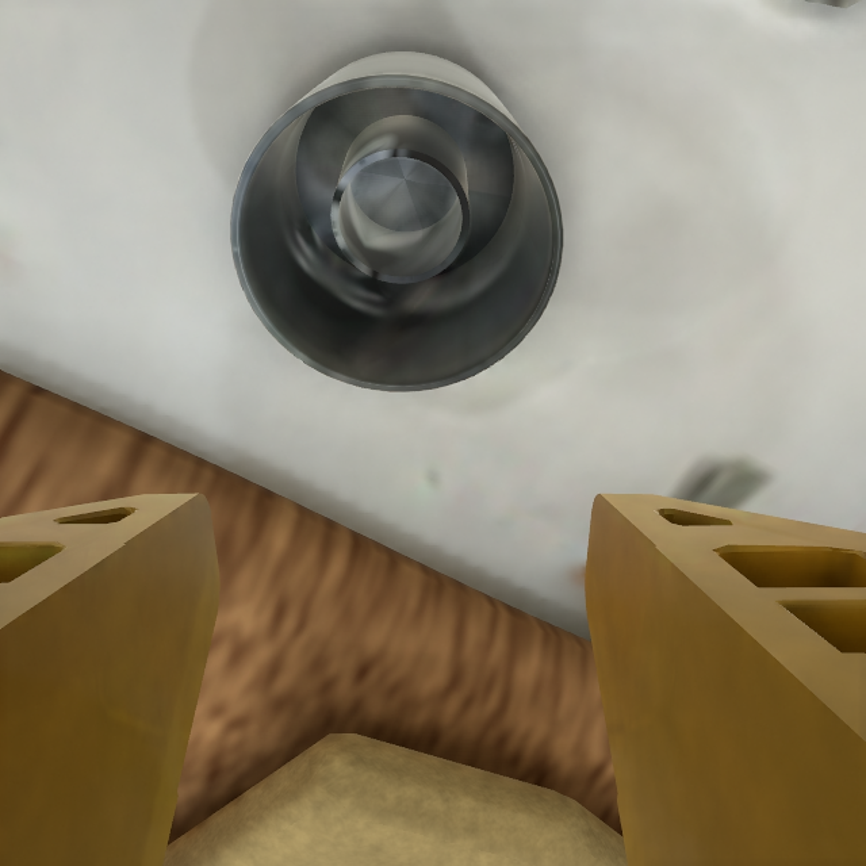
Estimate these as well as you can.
To grasp the small dark cup, the gripper must open about 6 centimeters.
From the lens, the small dark cup is about 20 centimeters away.
